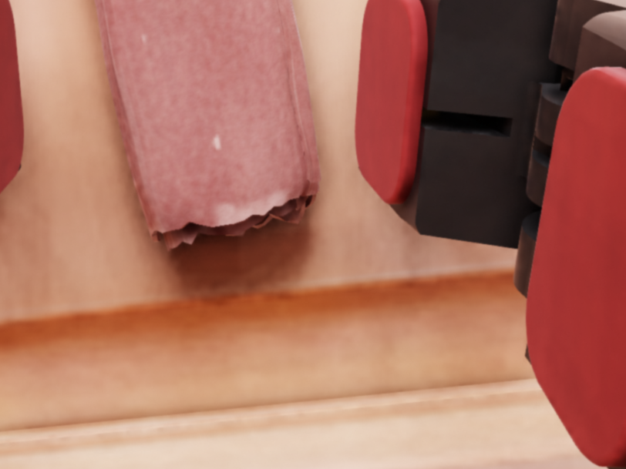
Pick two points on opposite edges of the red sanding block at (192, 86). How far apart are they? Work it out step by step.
Actual size ≈ 3.9 cm
Edge pixels: (113, 103), (305, 64)
Apparent size = √((305 − 113)² + (103 − 64)²) = 196 px
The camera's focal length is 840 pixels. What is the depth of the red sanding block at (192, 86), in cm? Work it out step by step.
Distance from the camera = focal length × actual size / apparent size = 840 × 3.9 / 196 = 16.7 cm
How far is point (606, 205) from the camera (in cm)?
7.4
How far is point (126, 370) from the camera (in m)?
0.19
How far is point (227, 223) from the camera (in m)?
0.16
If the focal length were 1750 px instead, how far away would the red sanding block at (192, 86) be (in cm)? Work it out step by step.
Distance from the camera = focal length × actual size / apparent size = 1750 × 3.9 / 196 = 34.8 cm
